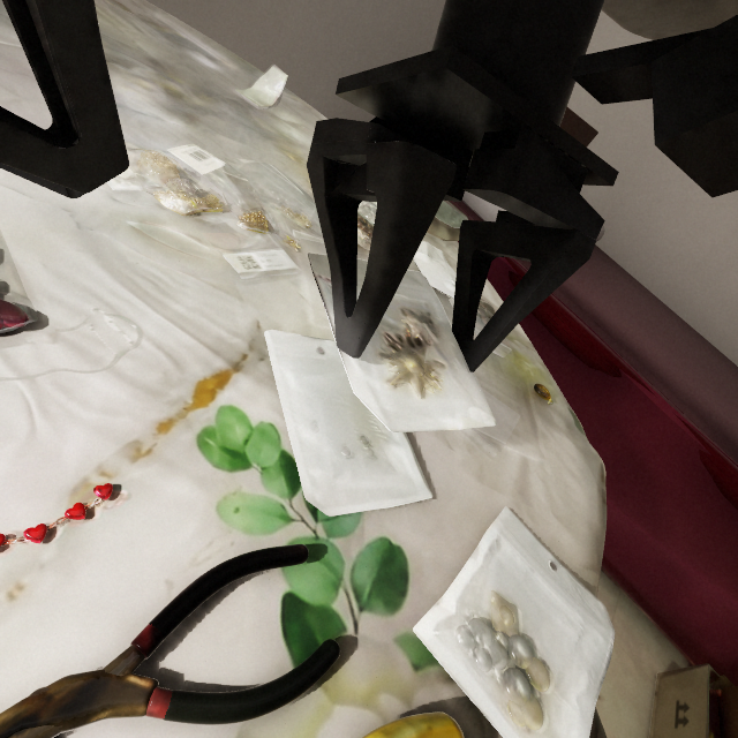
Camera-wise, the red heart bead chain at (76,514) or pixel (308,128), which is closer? The red heart bead chain at (76,514), I think.
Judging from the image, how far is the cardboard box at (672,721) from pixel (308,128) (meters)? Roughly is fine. Approximately 1.58 m.
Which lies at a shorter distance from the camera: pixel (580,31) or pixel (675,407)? That's pixel (580,31).
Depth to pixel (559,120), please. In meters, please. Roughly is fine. Maybe 0.17 m.
